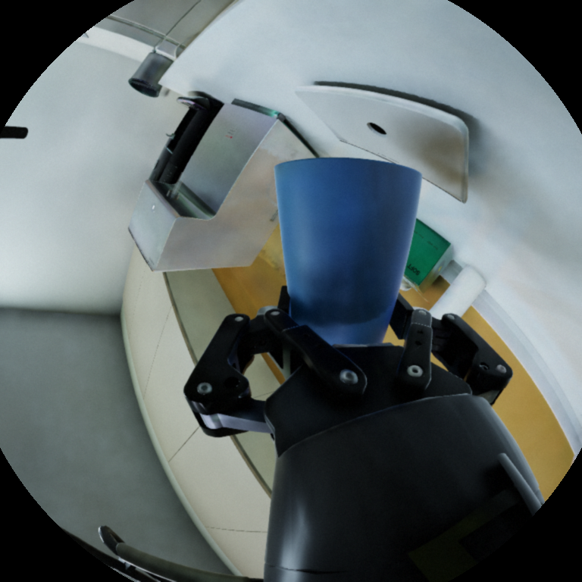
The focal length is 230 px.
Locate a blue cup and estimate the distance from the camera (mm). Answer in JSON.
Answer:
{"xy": [370, 209], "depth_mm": 89}

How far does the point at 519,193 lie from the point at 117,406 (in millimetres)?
1870

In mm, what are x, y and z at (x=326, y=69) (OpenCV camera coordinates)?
(31, -194, 130)

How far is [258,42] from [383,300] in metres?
0.26

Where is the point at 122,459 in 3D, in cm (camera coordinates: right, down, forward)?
(-102.0, 102.0, 83.5)

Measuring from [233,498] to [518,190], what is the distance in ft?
2.94

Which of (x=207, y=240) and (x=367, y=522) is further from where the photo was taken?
(x=207, y=240)

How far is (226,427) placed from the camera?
0.237 ft

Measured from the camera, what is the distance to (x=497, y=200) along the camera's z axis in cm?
13.0

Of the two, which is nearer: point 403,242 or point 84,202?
point 403,242

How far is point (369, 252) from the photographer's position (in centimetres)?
9.8

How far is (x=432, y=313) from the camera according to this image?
41.4 centimetres

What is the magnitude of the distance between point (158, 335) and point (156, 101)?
1253 millimetres

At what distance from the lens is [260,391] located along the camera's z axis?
0.71 metres

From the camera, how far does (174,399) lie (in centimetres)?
72.8

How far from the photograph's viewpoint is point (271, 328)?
11.0 centimetres

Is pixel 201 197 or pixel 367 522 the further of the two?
pixel 201 197

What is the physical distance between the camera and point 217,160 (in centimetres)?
40.3

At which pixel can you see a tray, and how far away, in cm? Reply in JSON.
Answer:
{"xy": [355, 92], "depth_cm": 12.1}

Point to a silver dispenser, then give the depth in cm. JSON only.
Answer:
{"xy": [227, 206], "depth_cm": 42.4}
